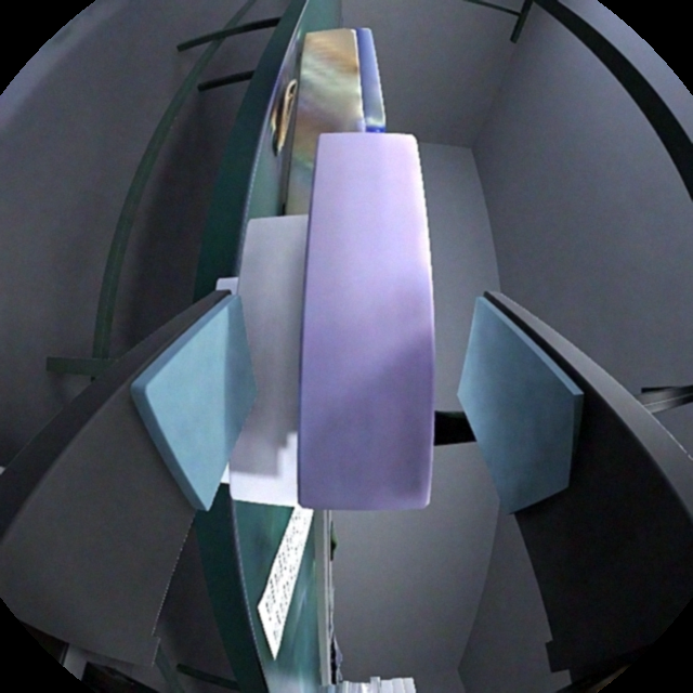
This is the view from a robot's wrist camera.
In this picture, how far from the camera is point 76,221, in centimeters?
Approx. 54.6 cm.
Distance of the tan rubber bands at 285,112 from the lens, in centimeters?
Approx. 21.0 cm.
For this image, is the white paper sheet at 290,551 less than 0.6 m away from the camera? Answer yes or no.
Yes.
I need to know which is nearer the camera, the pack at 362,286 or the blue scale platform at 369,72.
The pack.
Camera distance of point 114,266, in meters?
Approx. 0.554 m.
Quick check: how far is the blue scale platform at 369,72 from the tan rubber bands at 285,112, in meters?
Approx. 0.134 m.
